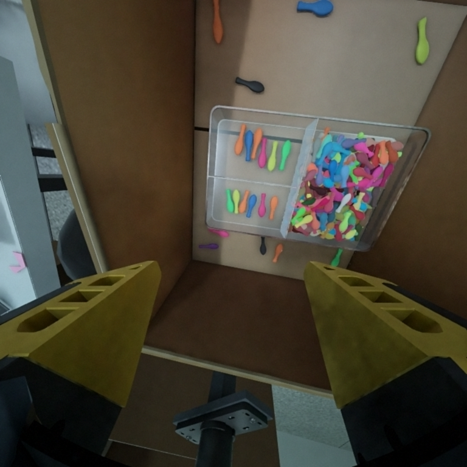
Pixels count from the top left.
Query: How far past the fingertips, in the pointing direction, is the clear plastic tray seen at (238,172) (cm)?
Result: About 23.3 cm
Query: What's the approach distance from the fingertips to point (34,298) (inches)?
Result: About 2.4 in
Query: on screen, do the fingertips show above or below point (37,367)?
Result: Above
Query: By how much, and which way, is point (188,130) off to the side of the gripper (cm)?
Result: Left 7.9 cm
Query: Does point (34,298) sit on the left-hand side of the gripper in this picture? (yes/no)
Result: Yes
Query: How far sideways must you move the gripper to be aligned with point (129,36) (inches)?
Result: Left 3.5 in
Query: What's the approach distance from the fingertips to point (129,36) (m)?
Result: About 0.130 m
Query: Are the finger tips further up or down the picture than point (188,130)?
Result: Down
